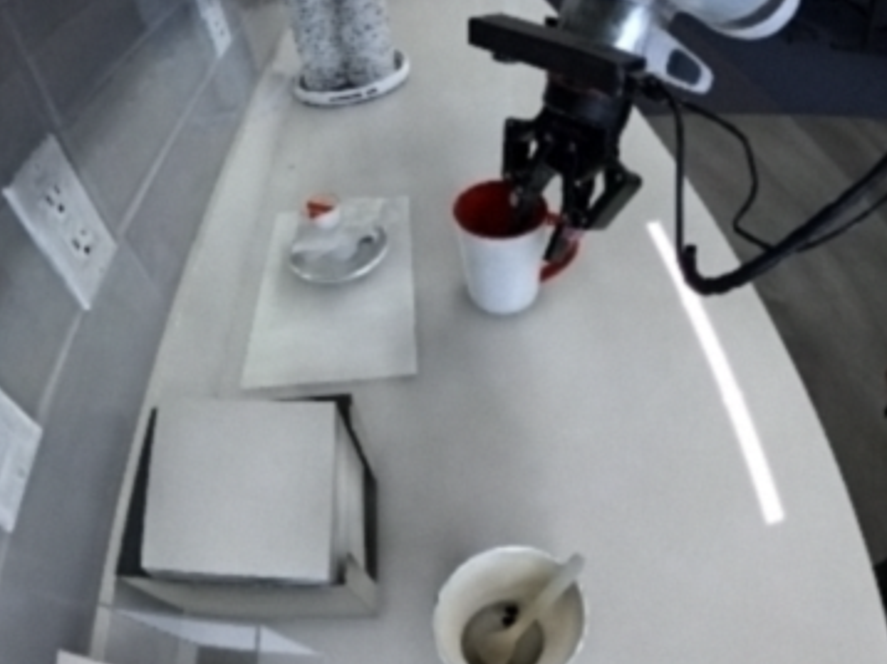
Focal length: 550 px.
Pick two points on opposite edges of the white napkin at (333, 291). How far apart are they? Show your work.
Real size: about 18.2 cm
Edge pixels: (258, 296), (413, 287)
Apparent size = sqrt((413 - 258)^2 + (296 - 287)^2) = 155 px
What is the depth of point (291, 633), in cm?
38.0
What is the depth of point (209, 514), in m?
0.326
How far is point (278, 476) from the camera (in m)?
0.344
